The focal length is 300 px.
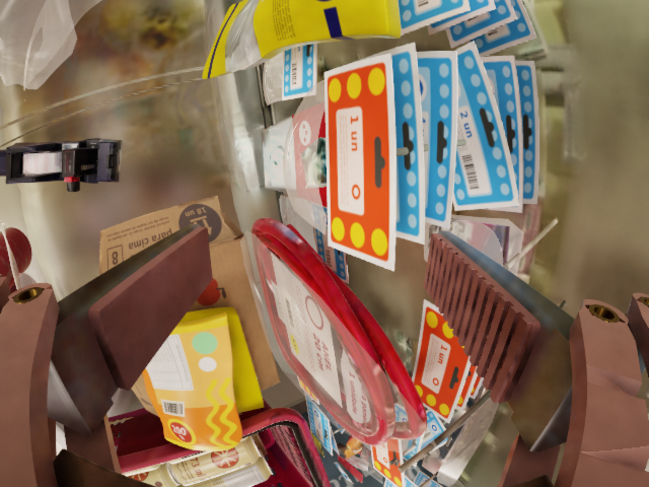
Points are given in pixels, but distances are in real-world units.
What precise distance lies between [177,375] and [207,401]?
4.1 centimetres

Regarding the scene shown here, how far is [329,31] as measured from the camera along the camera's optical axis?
0.427 ft

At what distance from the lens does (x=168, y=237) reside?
0.259ft

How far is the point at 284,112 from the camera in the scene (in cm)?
41.0

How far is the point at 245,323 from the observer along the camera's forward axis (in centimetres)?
34.7

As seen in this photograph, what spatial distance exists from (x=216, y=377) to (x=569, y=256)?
1.133 ft

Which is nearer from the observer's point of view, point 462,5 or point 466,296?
point 466,296

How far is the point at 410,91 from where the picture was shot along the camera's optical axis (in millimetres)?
126

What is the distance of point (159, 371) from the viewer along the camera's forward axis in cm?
26.0

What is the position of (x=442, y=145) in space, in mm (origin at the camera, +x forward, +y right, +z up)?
(139, 59, 49)

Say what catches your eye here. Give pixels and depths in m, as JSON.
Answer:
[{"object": "orange snack bag", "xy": [184, 379], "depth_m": 0.263}, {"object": "dark blue price gun", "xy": [37, 155], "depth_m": 0.195}, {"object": "red pressure cooker seal", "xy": [371, 403], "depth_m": 0.162}]

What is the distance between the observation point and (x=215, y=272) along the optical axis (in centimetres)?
31.0

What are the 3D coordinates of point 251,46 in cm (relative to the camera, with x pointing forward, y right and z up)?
(18.4, -5.3, 14.4)

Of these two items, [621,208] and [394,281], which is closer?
[621,208]

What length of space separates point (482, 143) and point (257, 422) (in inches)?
14.94

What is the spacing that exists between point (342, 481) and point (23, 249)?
2.274ft

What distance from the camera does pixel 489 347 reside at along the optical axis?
2.11 inches
